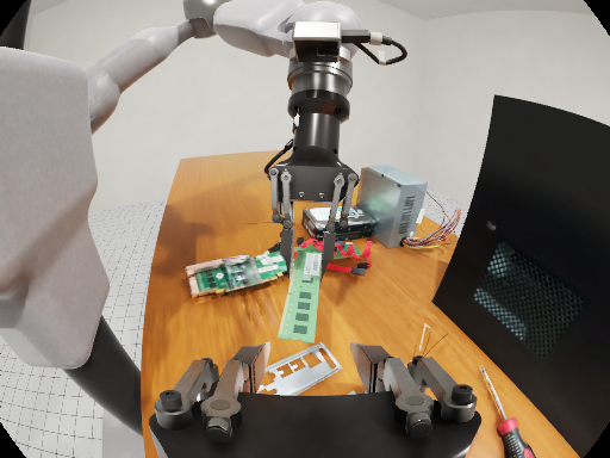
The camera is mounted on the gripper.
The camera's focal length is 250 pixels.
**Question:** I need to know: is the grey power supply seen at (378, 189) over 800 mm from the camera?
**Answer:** No

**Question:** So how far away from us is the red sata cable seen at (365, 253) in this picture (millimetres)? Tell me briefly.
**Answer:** About 466 mm from the camera.

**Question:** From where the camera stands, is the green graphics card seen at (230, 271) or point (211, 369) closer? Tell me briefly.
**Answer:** Point (211, 369) is nearer the lens.

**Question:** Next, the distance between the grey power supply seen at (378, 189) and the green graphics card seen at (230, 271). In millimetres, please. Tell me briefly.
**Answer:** I get 361 mm.

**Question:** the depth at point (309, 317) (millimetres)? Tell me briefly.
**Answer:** Roughly 210 mm from the viewpoint.

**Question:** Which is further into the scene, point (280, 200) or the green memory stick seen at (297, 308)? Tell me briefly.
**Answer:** The farther one is point (280, 200).

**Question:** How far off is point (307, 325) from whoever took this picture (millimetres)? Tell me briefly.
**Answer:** Approximately 203 mm.

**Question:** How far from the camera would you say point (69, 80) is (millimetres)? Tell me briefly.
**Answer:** 166 mm or so.

